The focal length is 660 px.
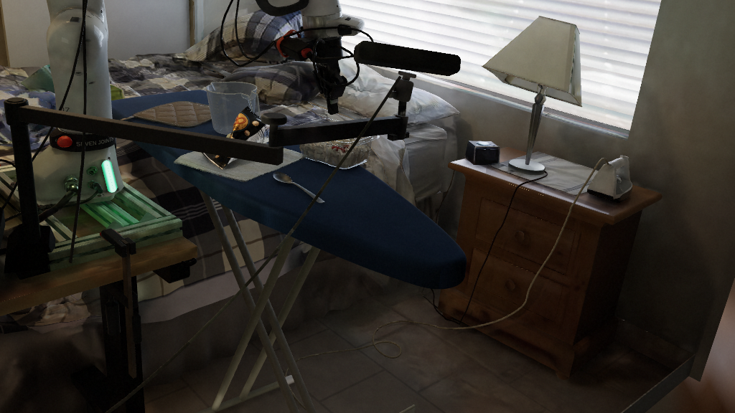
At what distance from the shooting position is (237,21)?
129.59 inches

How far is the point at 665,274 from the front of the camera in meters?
2.449

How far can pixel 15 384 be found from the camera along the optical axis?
6.133 feet

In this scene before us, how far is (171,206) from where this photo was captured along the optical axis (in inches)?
79.16

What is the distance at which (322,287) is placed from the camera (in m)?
2.597

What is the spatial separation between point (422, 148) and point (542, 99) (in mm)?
577

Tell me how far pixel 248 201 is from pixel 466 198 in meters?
1.280

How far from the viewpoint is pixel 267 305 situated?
5.890 feet

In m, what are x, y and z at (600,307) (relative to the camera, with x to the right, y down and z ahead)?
(0.844, 0.366, 2.399)

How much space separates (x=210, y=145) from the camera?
0.987m

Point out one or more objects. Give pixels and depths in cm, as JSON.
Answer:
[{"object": "white iron", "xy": [605, 178], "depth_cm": 216.5}, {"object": "table lamp", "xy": [547, 43], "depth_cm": 217.8}, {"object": "black alarm clock", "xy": [487, 150], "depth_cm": 243.6}, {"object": "beige quilted pot holder", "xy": [168, 114], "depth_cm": 187.4}]

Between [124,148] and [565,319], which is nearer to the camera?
[124,148]

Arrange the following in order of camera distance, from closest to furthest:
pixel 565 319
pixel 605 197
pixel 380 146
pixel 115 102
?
pixel 115 102 < pixel 605 197 < pixel 565 319 < pixel 380 146

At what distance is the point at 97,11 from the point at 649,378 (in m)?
2.170

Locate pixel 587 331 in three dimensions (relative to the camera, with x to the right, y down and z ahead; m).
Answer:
(0.792, 0.451, 2.382)

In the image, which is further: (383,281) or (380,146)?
(383,281)

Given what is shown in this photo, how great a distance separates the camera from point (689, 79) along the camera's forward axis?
224.7cm

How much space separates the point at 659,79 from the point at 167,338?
1.894 meters
